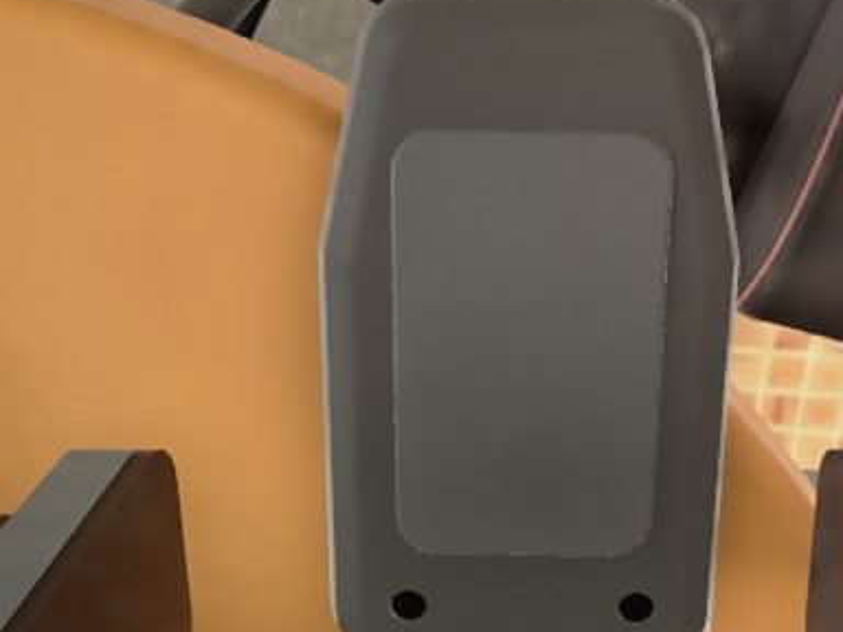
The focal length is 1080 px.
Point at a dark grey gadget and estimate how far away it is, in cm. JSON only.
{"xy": [508, 354], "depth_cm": 9.6}
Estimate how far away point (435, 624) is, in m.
0.105
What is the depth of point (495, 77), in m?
0.090
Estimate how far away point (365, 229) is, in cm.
9.3
